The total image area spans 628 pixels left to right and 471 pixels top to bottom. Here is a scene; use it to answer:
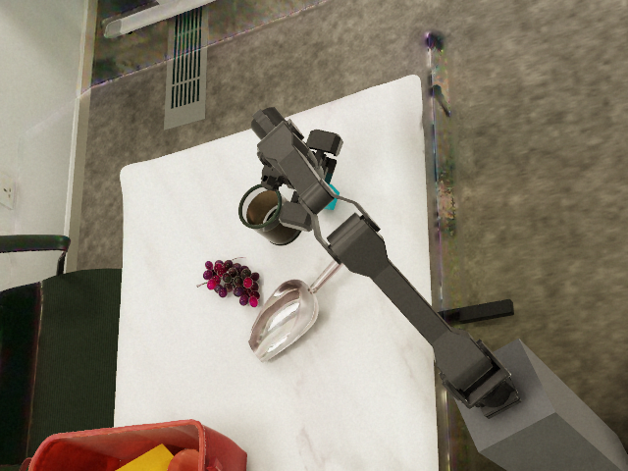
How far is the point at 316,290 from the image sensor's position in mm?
1993

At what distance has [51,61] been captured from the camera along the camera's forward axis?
11.300ft

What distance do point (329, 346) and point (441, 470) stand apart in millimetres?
728

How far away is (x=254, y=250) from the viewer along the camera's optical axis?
215.6 cm

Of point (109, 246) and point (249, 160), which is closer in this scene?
point (249, 160)

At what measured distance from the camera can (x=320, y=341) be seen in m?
2.015

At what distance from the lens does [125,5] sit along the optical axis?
12.029 feet

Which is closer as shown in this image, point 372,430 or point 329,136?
point 372,430

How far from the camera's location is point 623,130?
269.8 centimetres

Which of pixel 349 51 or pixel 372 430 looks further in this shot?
pixel 349 51

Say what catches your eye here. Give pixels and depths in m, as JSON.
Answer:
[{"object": "silver metal scoop", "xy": [279, 314], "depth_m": 2.063}, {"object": "grapes", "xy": [213, 276], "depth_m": 2.145}]

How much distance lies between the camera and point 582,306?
258.1 cm

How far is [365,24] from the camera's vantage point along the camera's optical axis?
318.1cm

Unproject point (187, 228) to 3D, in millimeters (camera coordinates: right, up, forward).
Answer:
(-252, 15, 2252)

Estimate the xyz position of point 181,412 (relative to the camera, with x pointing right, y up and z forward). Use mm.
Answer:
(-248, -330, 2094)

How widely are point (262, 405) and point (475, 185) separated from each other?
3.414 ft

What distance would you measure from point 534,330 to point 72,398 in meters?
1.082

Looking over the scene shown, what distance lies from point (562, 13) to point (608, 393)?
3.324ft
